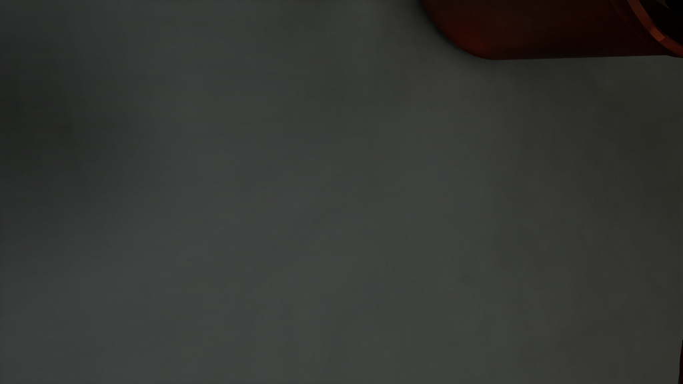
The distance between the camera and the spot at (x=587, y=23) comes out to 0.239m.
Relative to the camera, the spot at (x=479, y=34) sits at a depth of 0.286m.
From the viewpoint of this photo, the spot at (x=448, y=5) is 0.285m away.
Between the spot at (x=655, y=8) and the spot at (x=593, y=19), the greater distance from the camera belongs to the spot at (x=655, y=8).
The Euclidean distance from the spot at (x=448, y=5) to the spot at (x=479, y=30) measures 0.017m.
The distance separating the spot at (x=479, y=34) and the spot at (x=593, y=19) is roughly 0.059m.
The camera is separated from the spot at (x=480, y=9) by 0.272m.
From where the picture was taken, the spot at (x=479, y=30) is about 0.283m away.
